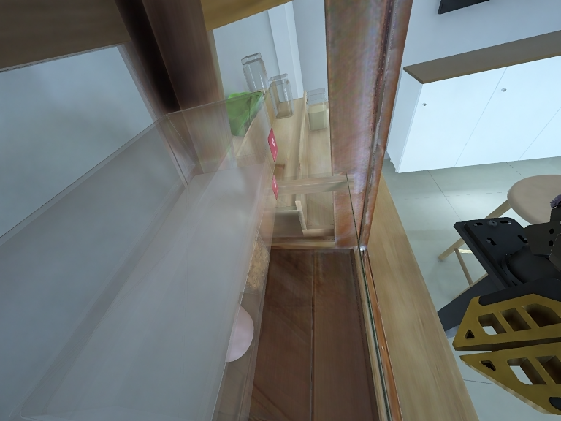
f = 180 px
(1) How far back from the lens is the spot at x=380, y=196?
Solution: 0.442 meters.
(2) which is deeper the spot at x=540, y=307 or the spot at x=204, y=72
Solution: The spot at x=204, y=72.
(3) Please tell me the depth of the spot at x=426, y=351 as seen from the camera.
Solution: 0.248 meters.
